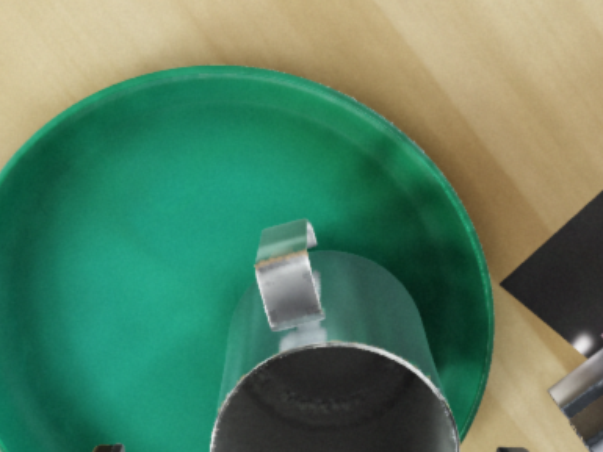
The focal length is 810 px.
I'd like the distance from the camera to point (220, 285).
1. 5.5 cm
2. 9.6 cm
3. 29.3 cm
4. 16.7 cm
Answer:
3
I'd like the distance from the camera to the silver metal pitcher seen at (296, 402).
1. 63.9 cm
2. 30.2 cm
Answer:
2
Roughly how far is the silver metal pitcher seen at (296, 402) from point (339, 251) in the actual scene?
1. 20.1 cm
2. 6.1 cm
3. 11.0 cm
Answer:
2
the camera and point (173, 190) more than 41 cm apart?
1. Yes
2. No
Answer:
2
